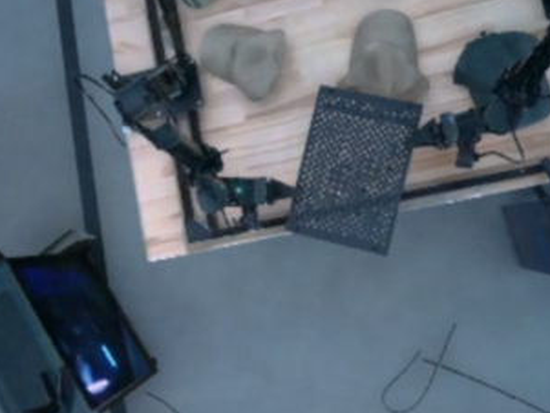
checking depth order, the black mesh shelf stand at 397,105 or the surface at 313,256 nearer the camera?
black mesh shelf stand at 397,105
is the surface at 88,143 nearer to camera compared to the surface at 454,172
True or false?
false
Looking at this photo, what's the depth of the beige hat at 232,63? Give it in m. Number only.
1.30
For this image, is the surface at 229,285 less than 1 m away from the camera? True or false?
false
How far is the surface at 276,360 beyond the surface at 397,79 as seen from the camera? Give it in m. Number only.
0.89
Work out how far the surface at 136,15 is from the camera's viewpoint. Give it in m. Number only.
1.39
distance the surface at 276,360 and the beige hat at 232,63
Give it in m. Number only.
1.24
